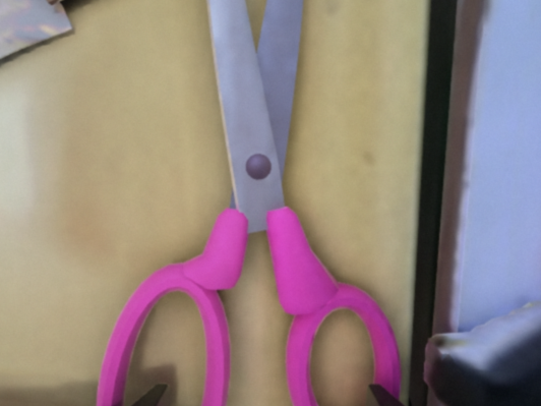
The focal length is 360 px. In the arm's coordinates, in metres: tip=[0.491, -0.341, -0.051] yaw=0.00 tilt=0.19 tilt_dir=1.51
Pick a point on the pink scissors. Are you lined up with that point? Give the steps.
Pink scissors: at (263, 73)
Where the gripper would land: (267, 360)
Offset right in the picture ≈ -0.001 m
Offset up in the picture ≈ 0.105 m
Picture right, in the arm's axes = (cos(yaw), sin(yaw)) = (cos(0.00), sin(0.00)) = (1.000, 0.000)
Picture up, in the arm's axes = (-sin(yaw), cos(yaw)) = (0.000, 1.000)
Move = offset right × picture right + offset up × picture up = -0.001 × (1.000, 0.000) + 0.105 × (0.000, 1.000) = (-0.001, 0.105) m
New position = tip + move = (0.491, -0.341) + (-0.001, 0.105) = (0.490, -0.236) m
Distance to move = √((-0.001)² + 0.105²) = 0.105 m
Lined up (within 0.02 m)? 0.105 ≥ 0.02, so no
